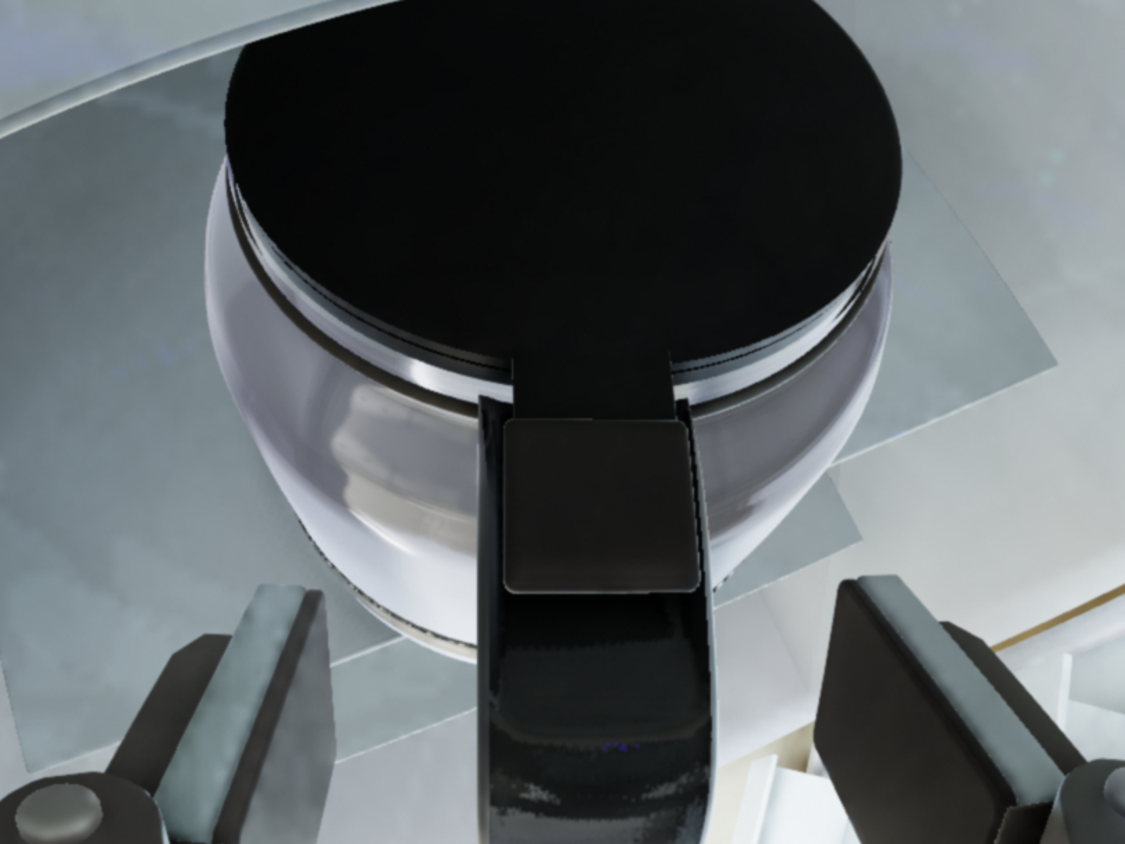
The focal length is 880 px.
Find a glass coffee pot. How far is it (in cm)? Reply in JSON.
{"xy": [651, 192], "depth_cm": 12.4}
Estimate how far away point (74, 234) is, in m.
0.314
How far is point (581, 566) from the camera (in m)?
0.104
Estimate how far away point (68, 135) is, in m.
0.335
